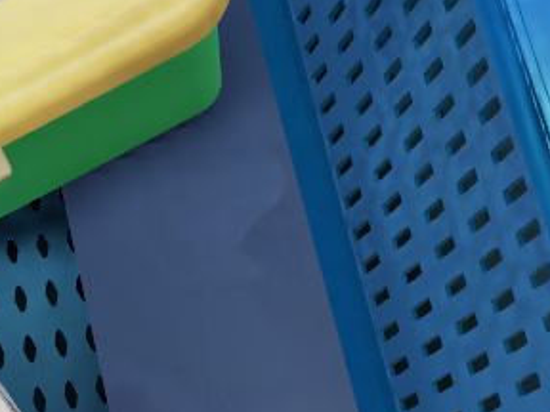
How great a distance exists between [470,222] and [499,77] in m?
0.03

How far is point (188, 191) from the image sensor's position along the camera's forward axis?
264 mm

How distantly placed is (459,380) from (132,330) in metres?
0.06

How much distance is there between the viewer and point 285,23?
0.31 m

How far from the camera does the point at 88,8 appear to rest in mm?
212

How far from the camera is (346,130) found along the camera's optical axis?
288 millimetres

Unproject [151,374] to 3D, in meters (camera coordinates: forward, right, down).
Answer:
(0.252, -0.024, 0.033)

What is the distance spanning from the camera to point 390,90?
26.7cm

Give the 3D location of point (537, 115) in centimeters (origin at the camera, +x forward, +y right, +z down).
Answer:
(21.8, 4.3, -1.5)

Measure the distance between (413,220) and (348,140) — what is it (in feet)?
0.10

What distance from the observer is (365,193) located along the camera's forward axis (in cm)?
28.3

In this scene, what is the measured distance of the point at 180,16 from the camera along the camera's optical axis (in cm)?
21.0

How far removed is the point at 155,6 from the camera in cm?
21.0

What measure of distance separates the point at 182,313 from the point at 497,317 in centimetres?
6.1

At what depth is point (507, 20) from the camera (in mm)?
223

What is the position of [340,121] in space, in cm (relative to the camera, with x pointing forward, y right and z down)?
(29.0, 1.5, -1.9)
